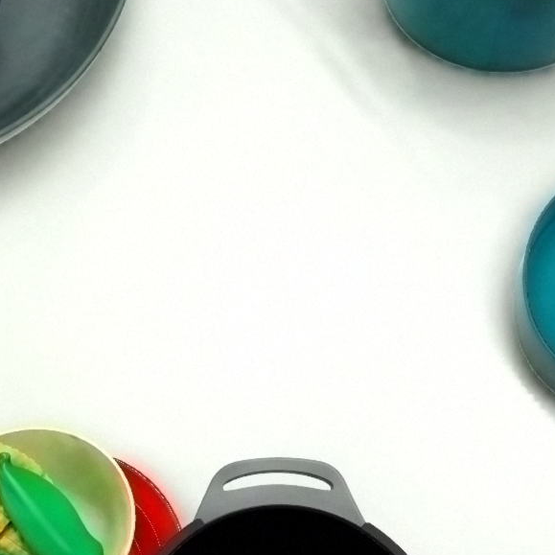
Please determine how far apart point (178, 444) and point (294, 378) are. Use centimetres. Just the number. 5.7
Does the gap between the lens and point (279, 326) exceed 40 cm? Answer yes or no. yes
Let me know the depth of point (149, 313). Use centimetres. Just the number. 76.1
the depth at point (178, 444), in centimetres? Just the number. 73.5
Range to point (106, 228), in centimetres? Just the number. 77.8
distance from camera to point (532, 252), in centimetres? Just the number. 77.9
